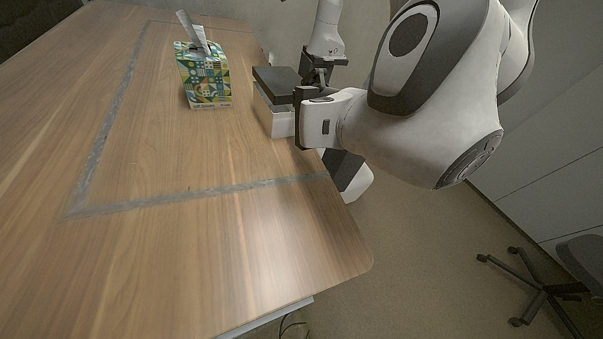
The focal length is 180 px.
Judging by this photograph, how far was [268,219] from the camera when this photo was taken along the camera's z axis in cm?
33.8

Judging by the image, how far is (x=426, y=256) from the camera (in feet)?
4.28

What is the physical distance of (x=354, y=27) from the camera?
4.564ft

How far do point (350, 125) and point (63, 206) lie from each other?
460mm

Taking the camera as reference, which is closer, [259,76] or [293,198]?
[293,198]

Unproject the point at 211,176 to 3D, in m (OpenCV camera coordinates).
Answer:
(-0.188, 0.014, 0.373)

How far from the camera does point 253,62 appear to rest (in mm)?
777

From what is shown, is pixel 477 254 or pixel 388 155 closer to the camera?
pixel 388 155

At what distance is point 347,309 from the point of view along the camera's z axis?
1.00m

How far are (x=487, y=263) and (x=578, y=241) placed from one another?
49.9 centimetres

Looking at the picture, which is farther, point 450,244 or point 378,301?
point 450,244

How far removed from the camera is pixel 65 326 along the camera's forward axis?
20.8 centimetres

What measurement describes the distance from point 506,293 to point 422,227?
2.039 ft

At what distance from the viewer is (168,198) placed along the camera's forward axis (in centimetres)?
32.6

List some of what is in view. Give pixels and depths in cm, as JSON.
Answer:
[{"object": "tissue box", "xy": [194, 70], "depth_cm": 43.1}, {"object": "black box lid", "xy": [278, 92], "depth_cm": 40.1}, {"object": "white tissue", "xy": [196, 39], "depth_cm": 46.0}]

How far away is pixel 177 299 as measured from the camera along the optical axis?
0.24 m

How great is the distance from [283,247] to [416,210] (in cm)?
164.7

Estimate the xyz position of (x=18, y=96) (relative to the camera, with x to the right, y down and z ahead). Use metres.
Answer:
(-0.647, -0.168, 0.411)
